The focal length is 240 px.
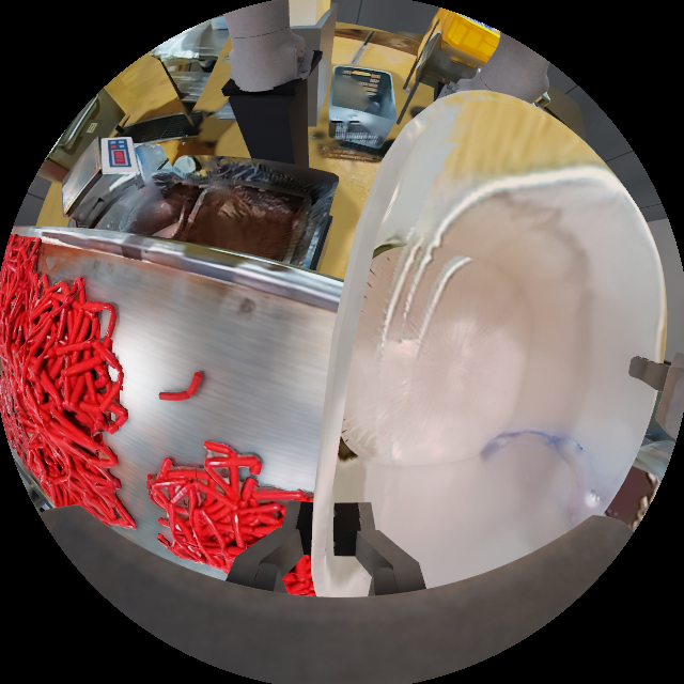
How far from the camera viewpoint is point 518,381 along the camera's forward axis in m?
0.260

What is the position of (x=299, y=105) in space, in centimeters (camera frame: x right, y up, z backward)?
(-10.4, 58.1, -37.9)

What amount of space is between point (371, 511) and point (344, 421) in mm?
175

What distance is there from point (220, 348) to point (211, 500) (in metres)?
0.313

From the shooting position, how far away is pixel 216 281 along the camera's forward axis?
0.333 metres

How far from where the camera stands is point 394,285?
0.231 meters

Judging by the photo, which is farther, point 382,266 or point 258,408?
point 258,408

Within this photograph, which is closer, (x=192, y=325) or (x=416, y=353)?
(x=416, y=353)

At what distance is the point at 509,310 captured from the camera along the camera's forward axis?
0.805ft

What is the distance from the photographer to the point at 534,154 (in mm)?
63

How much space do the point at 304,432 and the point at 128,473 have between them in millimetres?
470

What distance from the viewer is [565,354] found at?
195mm

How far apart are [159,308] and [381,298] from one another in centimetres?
36.2

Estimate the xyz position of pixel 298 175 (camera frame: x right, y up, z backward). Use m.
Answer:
(-0.117, 0.450, -0.536)

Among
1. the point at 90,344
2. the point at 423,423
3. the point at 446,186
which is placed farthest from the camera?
the point at 90,344

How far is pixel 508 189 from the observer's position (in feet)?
0.331

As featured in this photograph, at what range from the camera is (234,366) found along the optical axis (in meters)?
0.350

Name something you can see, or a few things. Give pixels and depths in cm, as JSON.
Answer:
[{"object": "digital scale", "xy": [123, 182], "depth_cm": 35.0}, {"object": "grey basket", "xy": [350, 88], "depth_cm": 91.4}]
